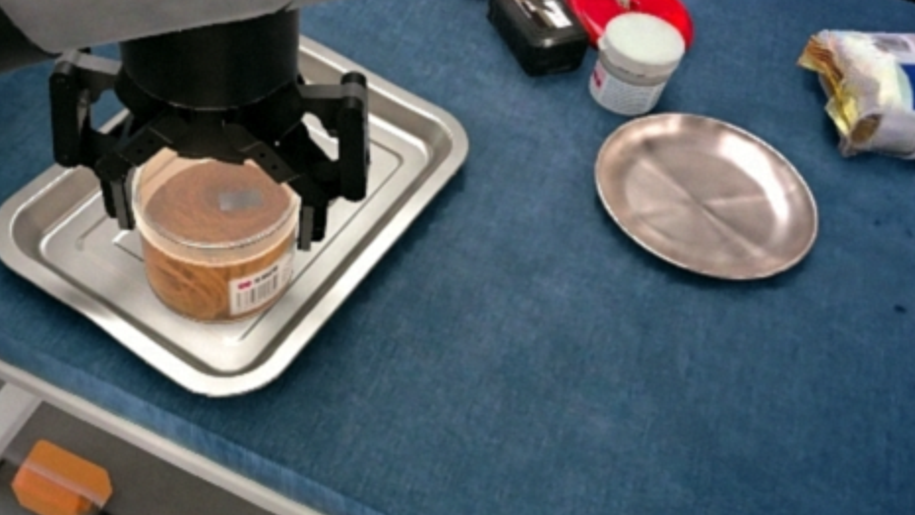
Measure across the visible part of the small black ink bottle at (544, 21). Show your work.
Actual span ~ 5.1 cm
Edge pixels: (508, 48), (568, 4)
Apparent span = sqrt((568 - 508)**2 + (48 - 4)**2) = 74 px
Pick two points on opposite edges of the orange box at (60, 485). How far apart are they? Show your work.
Actual span ~ 11.3 cm
Edge pixels: (21, 466), (101, 506)
Apparent span = sqrt((101 - 21)**2 + (506 - 466)**2) = 89 px
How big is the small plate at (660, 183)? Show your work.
Actual span ~ 13.9 cm
Edge pixels: (602, 144), (810, 248)
Apparent span = sqrt((810 - 602)**2 + (248 - 144)**2) = 233 px
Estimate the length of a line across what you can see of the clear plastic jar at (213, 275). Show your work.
Actual span ~ 7.7 cm
Edge pixels: (147, 280), (293, 271)
Apparent span = sqrt((293 - 147)**2 + (280 - 271)**2) = 146 px
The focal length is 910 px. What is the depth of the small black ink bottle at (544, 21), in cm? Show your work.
Depth = focal length * actual span / apparent span = 910 * 5.1 / 74 = 62.7 cm
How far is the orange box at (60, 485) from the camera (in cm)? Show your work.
Depth = focal length * actual span / apparent span = 910 * 11.3 / 89 = 115.5 cm
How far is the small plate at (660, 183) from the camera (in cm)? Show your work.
Depth = focal length * actual span / apparent span = 910 * 13.9 / 233 = 54.3 cm
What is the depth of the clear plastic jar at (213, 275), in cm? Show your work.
Depth = focal length * actual span / apparent span = 910 * 7.7 / 146 = 48.0 cm
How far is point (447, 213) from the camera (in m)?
0.56
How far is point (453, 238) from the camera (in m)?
0.54
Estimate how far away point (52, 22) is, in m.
0.20
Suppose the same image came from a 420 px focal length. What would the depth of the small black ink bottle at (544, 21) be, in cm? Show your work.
Depth = focal length * actual span / apparent span = 420 * 5.1 / 74 = 28.9 cm
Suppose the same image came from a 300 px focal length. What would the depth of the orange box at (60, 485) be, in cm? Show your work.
Depth = focal length * actual span / apparent span = 300 * 11.3 / 89 = 38.1 cm
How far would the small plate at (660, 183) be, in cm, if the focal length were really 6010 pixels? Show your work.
Depth = focal length * actual span / apparent span = 6010 * 13.9 / 233 = 358.5 cm
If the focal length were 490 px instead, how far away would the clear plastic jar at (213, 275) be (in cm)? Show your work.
Depth = focal length * actual span / apparent span = 490 * 7.7 / 146 = 25.8 cm
